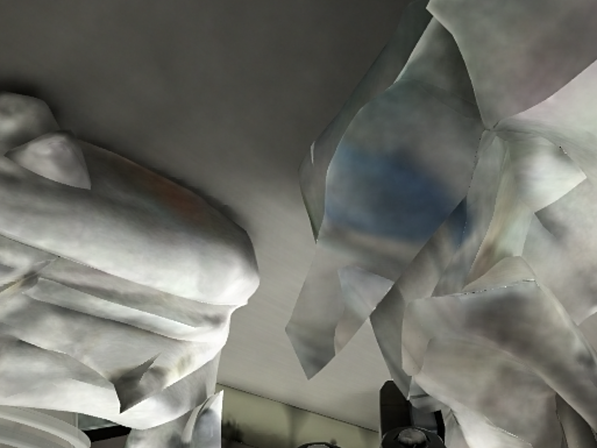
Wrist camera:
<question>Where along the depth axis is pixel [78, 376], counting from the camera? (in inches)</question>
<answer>I'd estimate 8.7 in.</answer>
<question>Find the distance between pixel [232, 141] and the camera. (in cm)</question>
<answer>Depth: 20.6 cm.</answer>
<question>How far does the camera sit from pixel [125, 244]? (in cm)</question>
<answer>Roughly 19.7 cm from the viewpoint.</answer>
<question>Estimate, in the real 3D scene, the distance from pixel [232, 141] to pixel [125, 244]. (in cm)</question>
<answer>Somewhere around 4.9 cm.</answer>
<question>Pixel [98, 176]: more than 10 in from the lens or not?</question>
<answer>Nope</answer>
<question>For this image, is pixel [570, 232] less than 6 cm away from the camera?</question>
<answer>Nope</answer>
